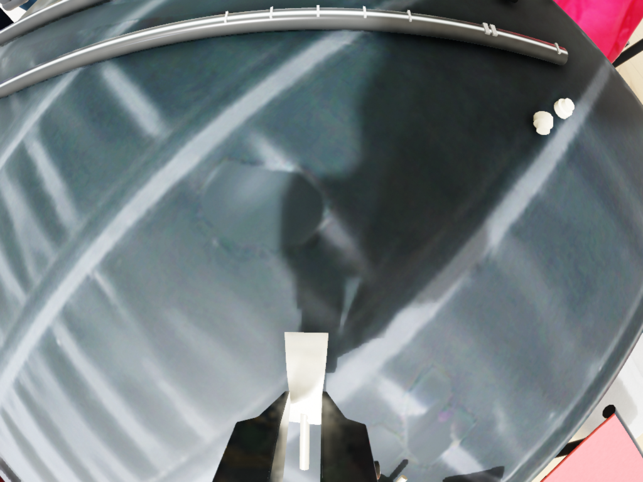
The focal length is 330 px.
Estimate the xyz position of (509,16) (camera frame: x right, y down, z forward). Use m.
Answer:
(0.128, -0.153, 0.159)

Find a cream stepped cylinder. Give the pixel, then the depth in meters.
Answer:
(539, 123), 0.143 meters

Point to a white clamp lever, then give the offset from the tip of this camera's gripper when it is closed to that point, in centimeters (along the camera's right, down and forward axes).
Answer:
(299,378), offset (-0.2, -1.0, -0.7)

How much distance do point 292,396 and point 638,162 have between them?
0.269 metres

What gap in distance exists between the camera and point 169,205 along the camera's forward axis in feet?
0.473

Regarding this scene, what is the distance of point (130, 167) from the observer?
5.75 inches

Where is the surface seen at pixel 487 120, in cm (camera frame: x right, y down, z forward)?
(8.8, -6.4, 15.0)

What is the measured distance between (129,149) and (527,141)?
0.706 feet

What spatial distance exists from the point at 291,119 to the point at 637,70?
5.091 ft

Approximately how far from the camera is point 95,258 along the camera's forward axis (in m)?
0.141

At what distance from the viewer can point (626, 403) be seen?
0.367 meters

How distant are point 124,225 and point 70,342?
76 mm

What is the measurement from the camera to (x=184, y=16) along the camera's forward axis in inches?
6.12

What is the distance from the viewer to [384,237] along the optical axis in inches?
5.66

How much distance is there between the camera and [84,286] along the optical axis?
5.51 inches

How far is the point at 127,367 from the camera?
0.136 m
